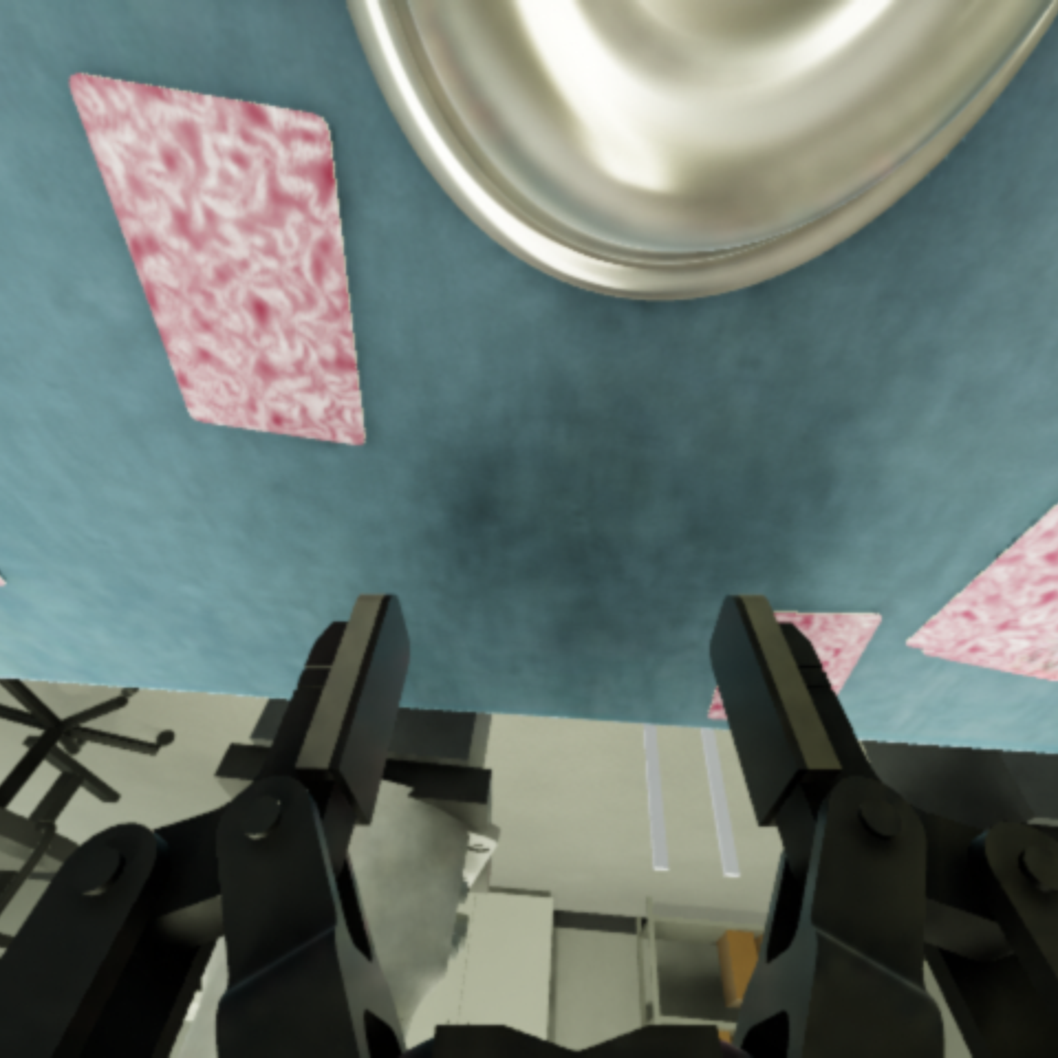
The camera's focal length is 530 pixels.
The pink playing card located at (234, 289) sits 142 millimetres from the camera.
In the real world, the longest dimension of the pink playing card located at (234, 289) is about 86 millimetres.
